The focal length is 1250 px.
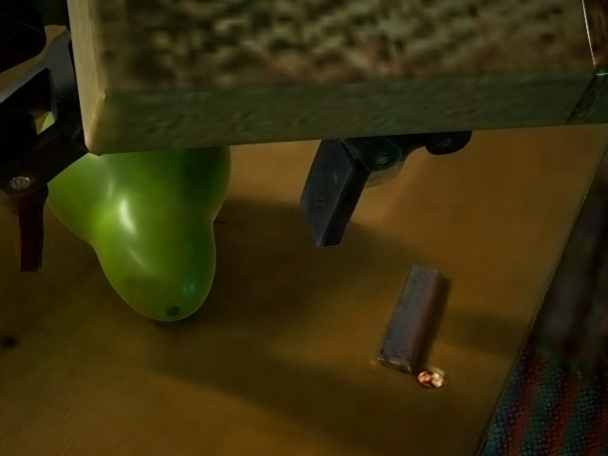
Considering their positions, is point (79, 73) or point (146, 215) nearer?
point (79, 73)

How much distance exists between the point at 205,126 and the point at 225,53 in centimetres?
1.4

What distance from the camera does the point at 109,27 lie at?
0.186m

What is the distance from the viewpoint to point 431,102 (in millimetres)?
209

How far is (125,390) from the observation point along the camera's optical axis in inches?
14.49

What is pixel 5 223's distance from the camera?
1.431 feet

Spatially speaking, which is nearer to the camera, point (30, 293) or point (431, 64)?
point (431, 64)

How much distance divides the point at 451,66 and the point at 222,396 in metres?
0.191

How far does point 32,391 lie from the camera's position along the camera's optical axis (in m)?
0.362

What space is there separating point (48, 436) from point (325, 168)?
0.113 m

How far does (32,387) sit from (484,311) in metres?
0.156

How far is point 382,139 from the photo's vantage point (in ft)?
1.152

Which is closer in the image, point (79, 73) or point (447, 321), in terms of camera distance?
point (79, 73)

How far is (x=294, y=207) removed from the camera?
47.2cm

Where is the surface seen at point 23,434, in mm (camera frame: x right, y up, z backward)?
(-78, -57, -347)

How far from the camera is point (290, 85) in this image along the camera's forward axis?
0.633 feet

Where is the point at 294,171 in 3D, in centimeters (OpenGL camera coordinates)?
(-0.4, 2.2, -49.6)

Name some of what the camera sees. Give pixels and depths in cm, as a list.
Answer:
- small flat strip (409, 332): 40.5 cm
